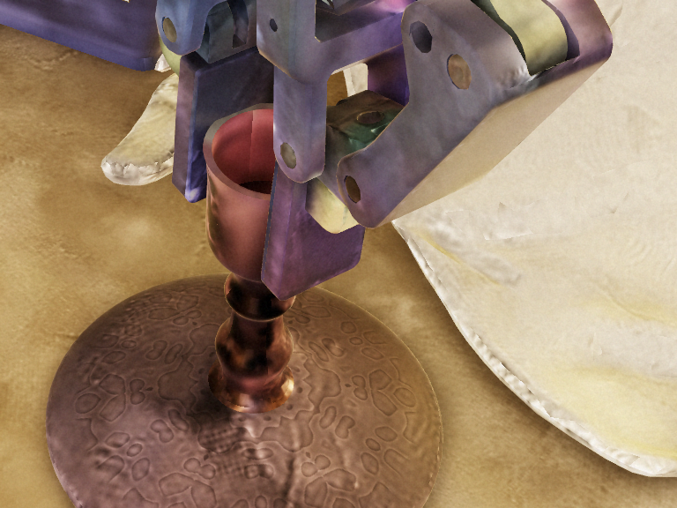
> For the spot at pixel (653, 230) and the spot at pixel (204, 28), which is farther from the camera?
[a] the spot at pixel (204, 28) [b] the spot at pixel (653, 230)
b
> What's the distance between the spot at pixel (204, 28) and the spot at pixel (479, 227)?
[a] 1.2 in [b] 2.5 in [c] 9.9 in [d] 4.9 in
d
> What's the depth to the spot at pixel (206, 409)?
[a] 33.8 in [b] 16.9 in
b
> Give the depth of the spot at pixel (479, 227) relative to the camera.
[a] 37.3 in [b] 18.6 in
b
> distance from camera to the spot at pixel (583, 287)?
[a] 12.8 in [b] 18.3 in
b
> Measure how far the spot at pixel (206, 409) and the spot at pixel (653, 230) are from each other.
[a] 8.5 in [b] 4.9 in
b
